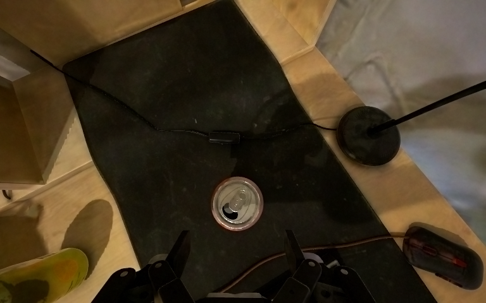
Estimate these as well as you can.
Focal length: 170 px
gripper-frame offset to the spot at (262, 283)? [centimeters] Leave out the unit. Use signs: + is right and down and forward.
(4, 15, 9)
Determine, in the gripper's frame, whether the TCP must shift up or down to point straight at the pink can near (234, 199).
up
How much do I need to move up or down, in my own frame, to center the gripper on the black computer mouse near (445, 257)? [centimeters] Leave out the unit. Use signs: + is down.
10
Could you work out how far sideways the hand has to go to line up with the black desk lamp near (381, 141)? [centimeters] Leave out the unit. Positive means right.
27
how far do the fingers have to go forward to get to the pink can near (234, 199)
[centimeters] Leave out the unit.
3
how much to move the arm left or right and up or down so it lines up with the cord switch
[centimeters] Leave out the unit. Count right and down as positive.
(-4, -9)
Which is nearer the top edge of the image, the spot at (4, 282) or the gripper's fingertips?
the gripper's fingertips
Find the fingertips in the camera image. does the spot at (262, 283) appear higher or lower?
lower
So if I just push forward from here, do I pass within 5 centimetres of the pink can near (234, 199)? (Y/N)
Y
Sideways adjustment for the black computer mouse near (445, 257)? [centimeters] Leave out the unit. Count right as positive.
32
